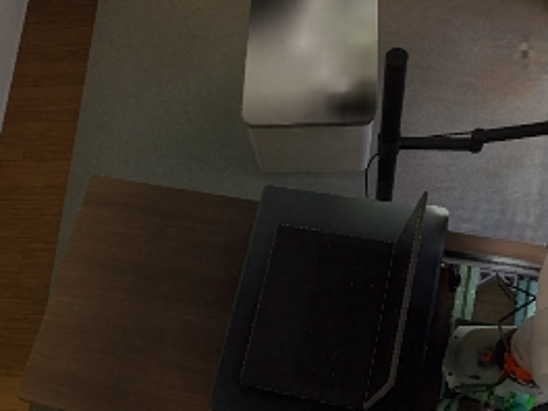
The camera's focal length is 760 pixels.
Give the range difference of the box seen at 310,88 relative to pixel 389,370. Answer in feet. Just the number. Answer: 4.0
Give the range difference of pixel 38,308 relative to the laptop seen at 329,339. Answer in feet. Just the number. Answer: 3.6
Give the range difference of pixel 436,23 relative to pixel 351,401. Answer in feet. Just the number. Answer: 5.0
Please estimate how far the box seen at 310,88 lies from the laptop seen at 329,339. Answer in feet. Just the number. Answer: 3.8
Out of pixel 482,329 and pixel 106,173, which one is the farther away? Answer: pixel 106,173
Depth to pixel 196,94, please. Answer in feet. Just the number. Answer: 9.6
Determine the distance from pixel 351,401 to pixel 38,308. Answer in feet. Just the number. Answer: 5.0
